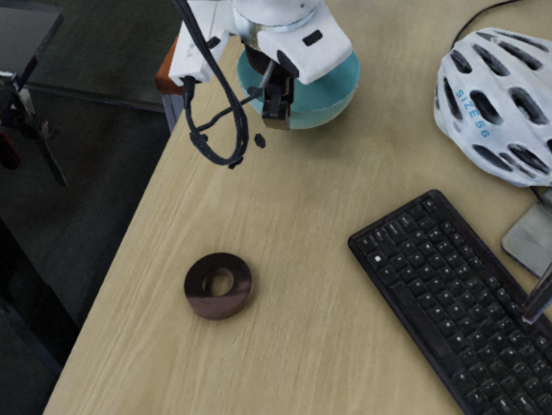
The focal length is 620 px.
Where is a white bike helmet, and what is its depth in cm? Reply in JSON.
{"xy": [485, 94], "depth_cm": 82.0}
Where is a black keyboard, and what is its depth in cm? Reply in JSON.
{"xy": [546, 379], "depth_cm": 65.7}
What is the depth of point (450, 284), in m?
0.721
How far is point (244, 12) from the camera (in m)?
0.600
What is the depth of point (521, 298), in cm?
71.4
